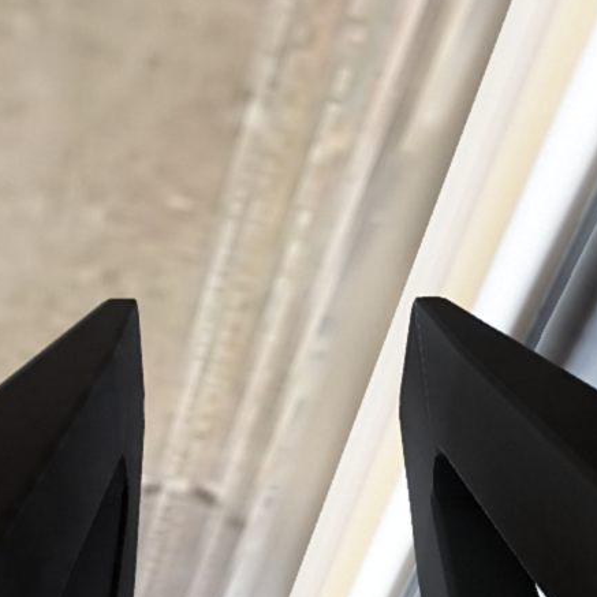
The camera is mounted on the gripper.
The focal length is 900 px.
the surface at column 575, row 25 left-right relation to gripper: right
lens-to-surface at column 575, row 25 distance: 11 cm
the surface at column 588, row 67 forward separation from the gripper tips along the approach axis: 3 cm
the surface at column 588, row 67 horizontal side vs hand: right
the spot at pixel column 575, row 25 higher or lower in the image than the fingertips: higher
